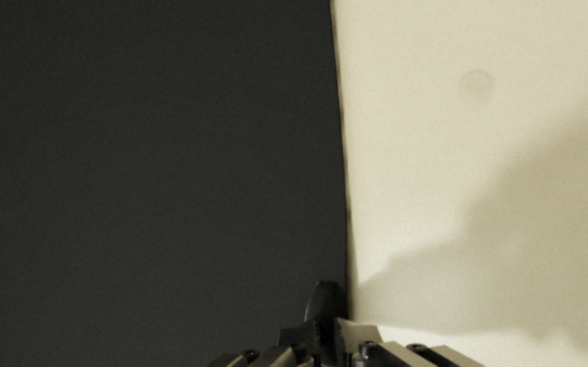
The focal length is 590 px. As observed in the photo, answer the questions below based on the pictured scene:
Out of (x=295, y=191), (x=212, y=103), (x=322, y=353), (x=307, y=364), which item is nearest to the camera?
(x=307, y=364)

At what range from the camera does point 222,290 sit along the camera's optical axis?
27.6 cm

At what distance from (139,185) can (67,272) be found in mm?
81

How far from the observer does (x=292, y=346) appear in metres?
0.169

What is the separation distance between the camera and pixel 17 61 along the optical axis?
34.8cm

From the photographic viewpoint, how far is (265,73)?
0.252 meters

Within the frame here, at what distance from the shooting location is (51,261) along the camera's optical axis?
34.8cm

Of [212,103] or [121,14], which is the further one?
[121,14]

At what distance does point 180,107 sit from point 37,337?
184 millimetres

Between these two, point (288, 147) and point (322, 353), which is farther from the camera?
point (288, 147)

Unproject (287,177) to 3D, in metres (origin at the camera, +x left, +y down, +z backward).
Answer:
(0.003, -0.003, -0.251)

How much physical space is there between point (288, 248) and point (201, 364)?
0.082 m

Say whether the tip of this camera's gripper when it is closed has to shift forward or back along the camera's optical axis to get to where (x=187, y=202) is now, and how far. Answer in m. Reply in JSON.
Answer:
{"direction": "forward", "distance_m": 0.047}

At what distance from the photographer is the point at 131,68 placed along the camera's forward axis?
29.7 centimetres

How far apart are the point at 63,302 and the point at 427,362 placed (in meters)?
0.262

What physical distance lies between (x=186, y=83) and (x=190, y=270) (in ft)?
0.292

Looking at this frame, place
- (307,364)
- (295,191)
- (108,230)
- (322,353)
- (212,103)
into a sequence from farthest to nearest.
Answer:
(108,230), (212,103), (295,191), (322,353), (307,364)

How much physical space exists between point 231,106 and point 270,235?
2.36 inches

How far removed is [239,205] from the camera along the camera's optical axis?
0.267 m

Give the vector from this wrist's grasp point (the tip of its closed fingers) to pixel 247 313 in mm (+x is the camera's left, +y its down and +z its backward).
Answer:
(34, 3, -32)

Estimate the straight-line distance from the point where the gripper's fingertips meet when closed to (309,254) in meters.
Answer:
0.029

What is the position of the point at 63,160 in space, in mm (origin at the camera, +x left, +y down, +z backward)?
(129, -13, -334)

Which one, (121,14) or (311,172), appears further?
(121,14)

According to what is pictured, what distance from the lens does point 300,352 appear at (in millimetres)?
165

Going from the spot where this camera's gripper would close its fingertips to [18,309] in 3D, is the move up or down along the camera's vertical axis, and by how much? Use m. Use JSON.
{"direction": "down", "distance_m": 0.023}

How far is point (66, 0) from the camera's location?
12.55 inches

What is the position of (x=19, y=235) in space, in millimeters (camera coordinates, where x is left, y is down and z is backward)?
(168, 32, -364)
